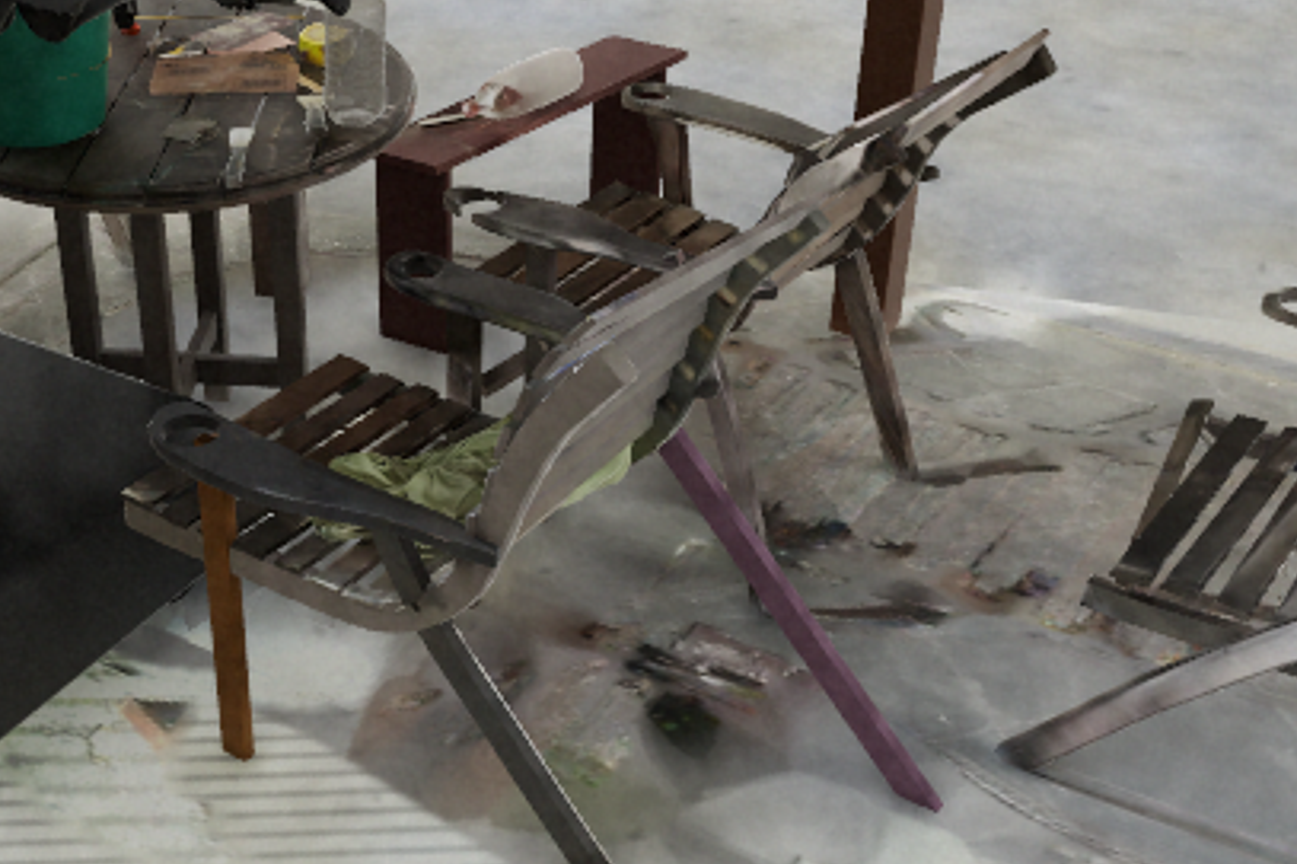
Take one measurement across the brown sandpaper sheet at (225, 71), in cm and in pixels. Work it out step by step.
Real size ≈ 22.0 cm
Endpoints: (153, 74), (298, 70)
Size in pixels = √((298 - 153)² + (74 - 70)²) = 145 px
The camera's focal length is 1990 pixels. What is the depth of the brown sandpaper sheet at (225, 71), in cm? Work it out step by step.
Depth = focal length × real size / size in pixels = 1990 × 22.0 / 145 = 301.9 cm
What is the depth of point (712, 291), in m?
2.36
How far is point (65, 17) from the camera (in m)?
2.14
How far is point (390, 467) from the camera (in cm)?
261.1
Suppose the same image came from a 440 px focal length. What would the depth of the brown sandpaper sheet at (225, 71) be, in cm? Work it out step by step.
Depth = focal length × real size / size in pixels = 440 × 22.0 / 145 = 66.8 cm
